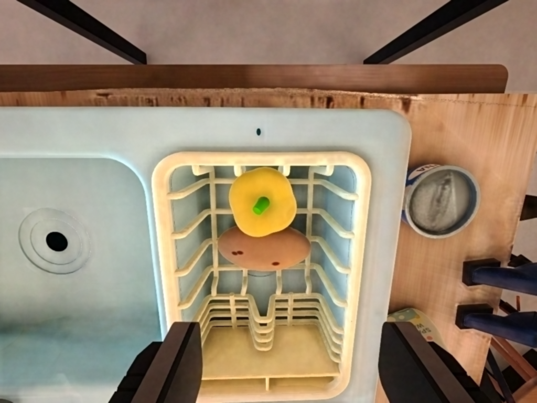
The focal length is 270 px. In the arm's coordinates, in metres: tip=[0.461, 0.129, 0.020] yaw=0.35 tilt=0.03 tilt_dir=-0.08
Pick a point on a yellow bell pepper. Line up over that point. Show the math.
Yellow bell pepper: at (260, 206)
Where the gripper would land: (274, 231)
Error right in the image ~ -0.009 m
Error up in the image ~ 0.021 m
Image right, in the arm's axes = (cos(yaw), sin(yaw)) = (cos(0.35), sin(0.35)) = (0.939, 0.343)
Image up, in the arm's axes = (-sin(yaw), cos(yaw)) = (-0.343, 0.939)
Move = error right * image right + error up * image up = -0.009 * (0.939, 0.343) + 0.021 * (-0.343, 0.939) = (-0.016, 0.017) m
Goal = tip + move = (0.461, 0.129) + (-0.016, 0.017) = (0.445, 0.146) m
Length of the move = sqrt((-0.016)**2 + 0.017**2) = 0.023 m
Lined up before moving (within 0.02 m)? 0.023 >= 0.02, so no
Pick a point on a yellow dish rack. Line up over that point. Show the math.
Yellow dish rack: at (314, 362)
Where the gripper would land: (274, 231)
Error right in the image ~ 0.031 m
Error up in the image ~ -0.106 m
Image right, in the arm's axes = (cos(yaw), sin(yaw)) = (cos(0.35), sin(0.35)) = (0.939, 0.343)
Image up, in the arm's axes = (-sin(yaw), cos(yaw)) = (-0.343, 0.939)
Move = error right * image right + error up * image up = 0.031 * (0.939, 0.343) + (-0.106) * (-0.343, 0.939) = (0.065, -0.089) m
Goal = tip + move = (0.461, 0.129) + (0.065, -0.089) = (0.526, 0.040) m
Length of the move = sqrt(0.065**2 + (-0.089)**2) = 0.110 m
Lined up before moving (within 0.02 m)? 0.110 >= 0.02, so no
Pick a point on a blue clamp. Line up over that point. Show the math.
Blue clamp: at (490, 267)
Where the gripper would land: (274, 231)
Error right in the image ~ 0.213 m
Error up in the image ~ -0.063 m
Image right, in the arm's axes = (cos(yaw), sin(yaw)) = (cos(0.35), sin(0.35)) = (0.939, 0.343)
Image up, in the arm's axes = (-sin(yaw), cos(yaw)) = (-0.343, 0.939)
Move = error right * image right + error up * image up = 0.213 * (0.939, 0.343) + (-0.063) * (-0.343, 0.939) = (0.222, 0.014) m
Goal = tip + move = (0.461, 0.129) + (0.222, 0.014) = (0.683, 0.143) m
Length of the move = sqrt(0.222**2 + 0.014**2) = 0.222 m
Lined up before moving (within 0.02 m)? 0.222 >= 0.02, so no
